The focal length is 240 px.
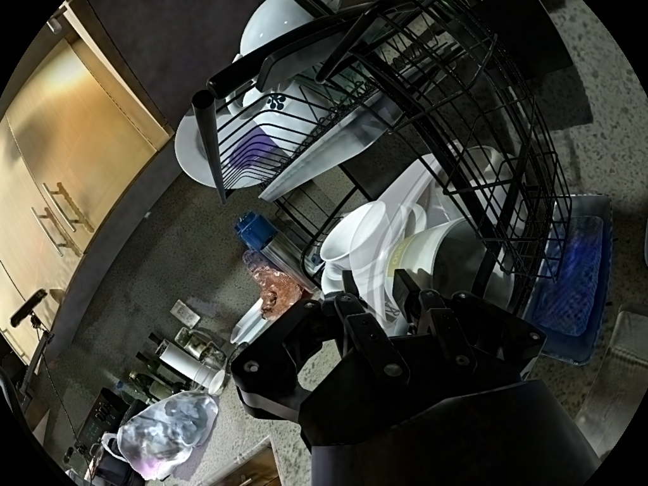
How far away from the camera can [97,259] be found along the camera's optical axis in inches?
22.34

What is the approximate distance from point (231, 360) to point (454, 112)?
0.75 meters

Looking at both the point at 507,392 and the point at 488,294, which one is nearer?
the point at 507,392

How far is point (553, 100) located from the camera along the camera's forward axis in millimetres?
145

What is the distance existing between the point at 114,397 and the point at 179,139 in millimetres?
1184

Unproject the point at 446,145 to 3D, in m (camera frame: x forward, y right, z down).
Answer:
(0.124, 0.072, -0.057)

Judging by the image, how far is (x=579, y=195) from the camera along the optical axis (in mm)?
161

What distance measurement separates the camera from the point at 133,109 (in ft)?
1.50

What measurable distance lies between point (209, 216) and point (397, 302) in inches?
33.26

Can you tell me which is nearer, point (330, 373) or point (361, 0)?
point (330, 373)

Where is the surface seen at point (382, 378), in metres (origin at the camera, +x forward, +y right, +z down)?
(0.064, 0.017, 0.040)

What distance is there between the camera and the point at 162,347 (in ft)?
2.08

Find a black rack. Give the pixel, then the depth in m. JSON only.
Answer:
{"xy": [511, 40], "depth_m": 0.092}

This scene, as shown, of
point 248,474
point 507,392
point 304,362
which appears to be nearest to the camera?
point 507,392

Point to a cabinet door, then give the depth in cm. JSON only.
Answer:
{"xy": [116, 62], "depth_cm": 17.7}

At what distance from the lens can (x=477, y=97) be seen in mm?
225

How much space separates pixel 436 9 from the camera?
143mm

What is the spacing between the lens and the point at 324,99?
9.80 inches

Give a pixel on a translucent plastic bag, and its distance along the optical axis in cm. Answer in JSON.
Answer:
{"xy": [145, 451], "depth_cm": 31.4}

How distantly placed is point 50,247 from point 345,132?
87.7 centimetres
